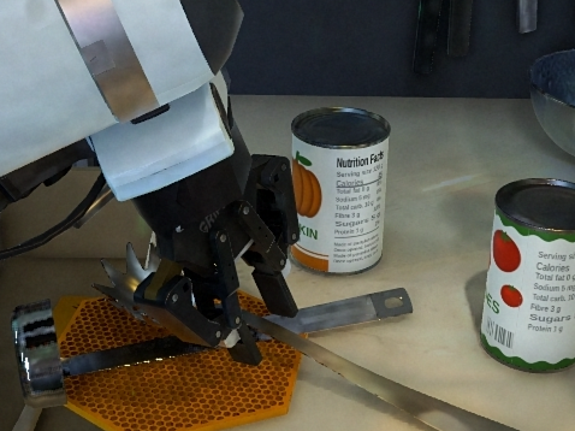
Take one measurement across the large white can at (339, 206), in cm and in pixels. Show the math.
Actual span ~ 13.4 cm
Endpoints: (339, 275), (341, 107)
Apparent span = sqrt((341 - 339)**2 + (275 - 107)**2) = 168 px
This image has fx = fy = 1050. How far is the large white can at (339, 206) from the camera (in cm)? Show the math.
Depth = focal length * actual span / apparent span = 1050 * 13.4 / 168 = 83.8 cm
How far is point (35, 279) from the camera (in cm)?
115.9
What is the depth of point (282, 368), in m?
0.70
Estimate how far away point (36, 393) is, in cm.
63.1
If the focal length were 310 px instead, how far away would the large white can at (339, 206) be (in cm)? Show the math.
Depth = focal length * actual span / apparent span = 310 * 13.4 / 168 = 24.7 cm
